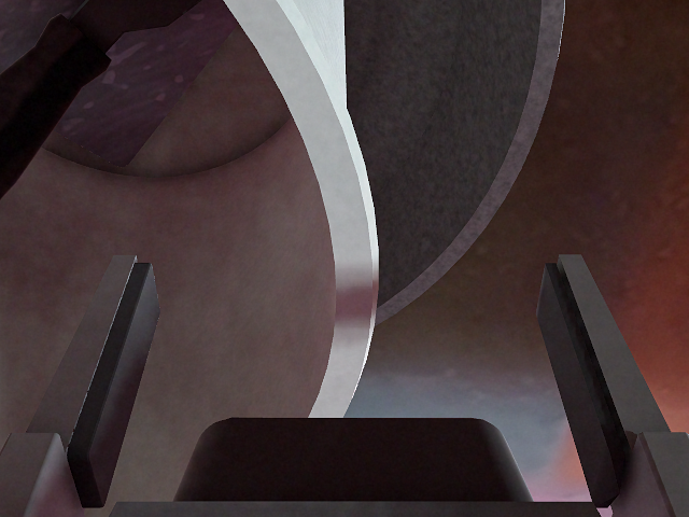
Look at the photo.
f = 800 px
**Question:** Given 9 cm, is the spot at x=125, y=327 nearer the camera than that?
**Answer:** no

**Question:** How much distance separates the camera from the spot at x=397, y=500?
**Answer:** The camera is 4.8 cm from the spot at x=397, y=500.

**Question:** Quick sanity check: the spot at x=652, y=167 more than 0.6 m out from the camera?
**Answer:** no

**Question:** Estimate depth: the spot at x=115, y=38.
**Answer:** The spot at x=115, y=38 sits about 27.6 cm away.

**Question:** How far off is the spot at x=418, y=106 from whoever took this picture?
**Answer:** Close to 31.8 cm.

